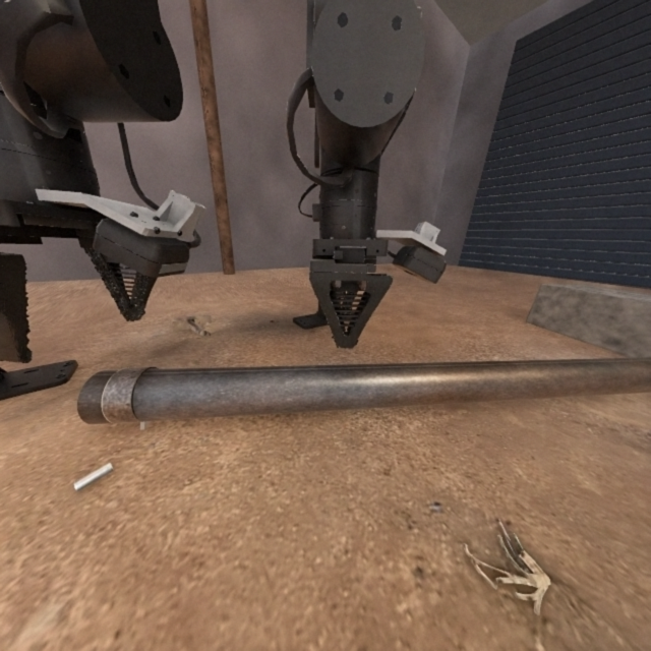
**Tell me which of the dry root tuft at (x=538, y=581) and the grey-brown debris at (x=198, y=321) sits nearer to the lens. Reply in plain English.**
In the depth comparison of the dry root tuft at (x=538, y=581) and the grey-brown debris at (x=198, y=321), the closer one is the dry root tuft.

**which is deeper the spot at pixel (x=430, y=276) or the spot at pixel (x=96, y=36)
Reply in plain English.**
Ranking the spot at pixel (x=430, y=276) and the spot at pixel (x=96, y=36) by depth, the farther comes out as the spot at pixel (x=430, y=276).

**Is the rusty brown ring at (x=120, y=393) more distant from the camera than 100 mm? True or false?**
true

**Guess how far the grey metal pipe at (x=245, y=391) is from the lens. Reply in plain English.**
The range from the camera to the grey metal pipe at (x=245, y=391) is 239 mm.

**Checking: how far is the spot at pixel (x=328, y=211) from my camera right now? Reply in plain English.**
The range from the camera to the spot at pixel (x=328, y=211) is 200 mm.

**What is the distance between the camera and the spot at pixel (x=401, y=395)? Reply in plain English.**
The distance between the lens and the spot at pixel (x=401, y=395) is 267 mm.

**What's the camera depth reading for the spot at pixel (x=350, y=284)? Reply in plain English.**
The scene depth at the spot at pixel (x=350, y=284) is 182 mm.

